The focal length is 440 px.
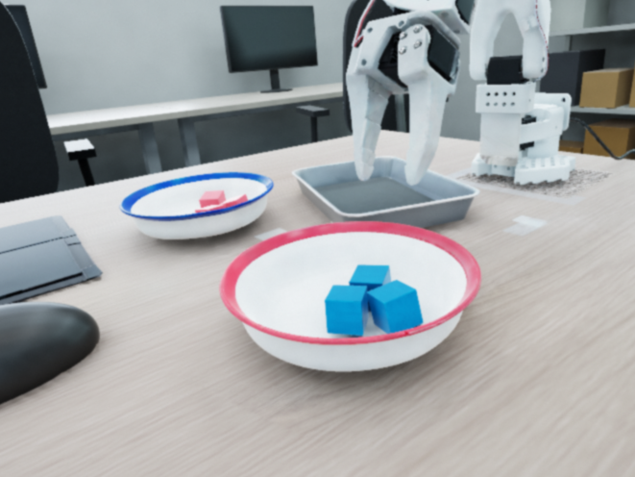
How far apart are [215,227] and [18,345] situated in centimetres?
17.6

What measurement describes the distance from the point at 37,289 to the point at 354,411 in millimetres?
262

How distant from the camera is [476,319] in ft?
0.826

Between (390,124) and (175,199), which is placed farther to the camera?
(390,124)

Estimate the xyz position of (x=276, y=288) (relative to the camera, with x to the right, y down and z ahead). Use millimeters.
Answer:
(-26, 31, 281)

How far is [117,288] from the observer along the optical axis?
0.328 metres

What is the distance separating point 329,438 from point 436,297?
108 millimetres

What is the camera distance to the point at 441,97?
0.844 ft

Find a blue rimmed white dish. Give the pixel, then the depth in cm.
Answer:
[175, 218], 36.1 cm

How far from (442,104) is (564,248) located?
15.7 cm

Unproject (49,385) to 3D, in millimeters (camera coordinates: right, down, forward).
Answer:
(-137, 74, 233)

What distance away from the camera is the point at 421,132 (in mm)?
252

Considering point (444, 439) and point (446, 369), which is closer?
point (444, 439)

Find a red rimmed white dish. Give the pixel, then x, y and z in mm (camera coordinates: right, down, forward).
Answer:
(284, 288), at (-20, 31, 285)

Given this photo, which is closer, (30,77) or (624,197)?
(624,197)

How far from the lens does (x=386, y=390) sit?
0.207 m

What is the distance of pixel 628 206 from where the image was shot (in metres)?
0.393

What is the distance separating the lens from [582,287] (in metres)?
0.274

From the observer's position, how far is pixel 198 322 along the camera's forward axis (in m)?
0.275
